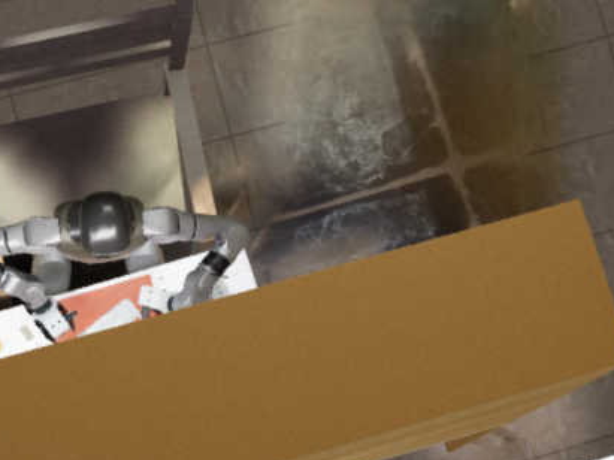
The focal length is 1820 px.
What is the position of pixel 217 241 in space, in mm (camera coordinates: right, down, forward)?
(-210, 26, 4259)

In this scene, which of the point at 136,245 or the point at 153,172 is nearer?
the point at 136,245

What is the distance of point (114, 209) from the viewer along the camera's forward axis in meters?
3.918

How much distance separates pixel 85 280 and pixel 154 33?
3.348ft

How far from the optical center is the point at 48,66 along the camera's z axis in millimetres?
4453

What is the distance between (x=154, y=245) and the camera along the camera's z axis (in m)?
4.509

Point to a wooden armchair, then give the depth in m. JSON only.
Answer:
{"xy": [3, 169], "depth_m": 4.795}

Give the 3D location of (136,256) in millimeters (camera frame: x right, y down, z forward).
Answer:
(-422, 65, 4494)

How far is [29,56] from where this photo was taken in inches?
170.42

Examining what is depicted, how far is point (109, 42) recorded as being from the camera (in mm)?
4360

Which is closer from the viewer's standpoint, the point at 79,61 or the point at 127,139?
the point at 79,61

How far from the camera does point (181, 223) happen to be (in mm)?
4153

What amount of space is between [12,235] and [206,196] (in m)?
0.656

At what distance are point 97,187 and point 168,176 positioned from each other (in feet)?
0.621

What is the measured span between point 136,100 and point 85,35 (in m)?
0.642

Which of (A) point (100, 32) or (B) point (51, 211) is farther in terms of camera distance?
(B) point (51, 211)

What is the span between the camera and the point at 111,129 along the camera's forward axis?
4856 mm

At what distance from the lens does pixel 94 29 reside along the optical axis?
13.873 feet
